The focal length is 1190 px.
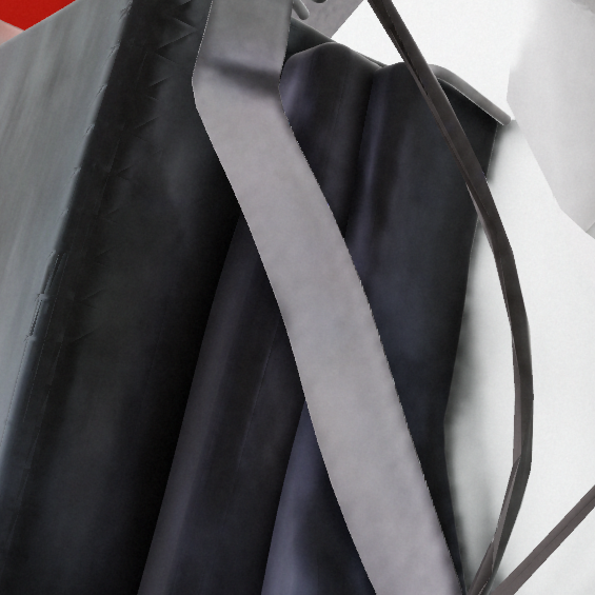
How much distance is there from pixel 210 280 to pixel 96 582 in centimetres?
15.1

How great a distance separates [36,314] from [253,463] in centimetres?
12.1

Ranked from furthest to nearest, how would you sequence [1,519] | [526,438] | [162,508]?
1. [162,508]
2. [1,519]
3. [526,438]

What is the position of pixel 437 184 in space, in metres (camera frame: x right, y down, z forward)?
(0.067, -0.054, 0.578)

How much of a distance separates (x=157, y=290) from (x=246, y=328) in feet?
0.159

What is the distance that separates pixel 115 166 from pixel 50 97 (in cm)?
9.3

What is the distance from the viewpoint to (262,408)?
1.780 feet

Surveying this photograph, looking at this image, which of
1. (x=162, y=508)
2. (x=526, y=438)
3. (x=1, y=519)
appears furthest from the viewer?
(x=162, y=508)

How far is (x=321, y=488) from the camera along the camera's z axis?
1.755 feet

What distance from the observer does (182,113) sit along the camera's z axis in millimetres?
570

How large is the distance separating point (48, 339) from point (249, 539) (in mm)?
128

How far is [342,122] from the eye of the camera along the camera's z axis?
0.568 m

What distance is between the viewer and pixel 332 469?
1.710ft

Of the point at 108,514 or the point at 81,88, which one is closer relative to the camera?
the point at 108,514

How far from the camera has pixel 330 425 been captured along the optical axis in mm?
521

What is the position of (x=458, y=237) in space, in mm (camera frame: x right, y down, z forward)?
(79, -30, 589)

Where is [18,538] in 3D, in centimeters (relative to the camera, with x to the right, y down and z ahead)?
(-12.4, 10.7, 52.3)

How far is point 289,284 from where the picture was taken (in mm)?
524

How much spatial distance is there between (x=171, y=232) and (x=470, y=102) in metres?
0.163

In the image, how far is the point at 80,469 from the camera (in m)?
0.539

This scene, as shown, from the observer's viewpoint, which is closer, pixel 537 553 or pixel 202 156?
pixel 537 553

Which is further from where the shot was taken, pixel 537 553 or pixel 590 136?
pixel 537 553

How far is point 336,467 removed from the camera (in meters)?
0.520
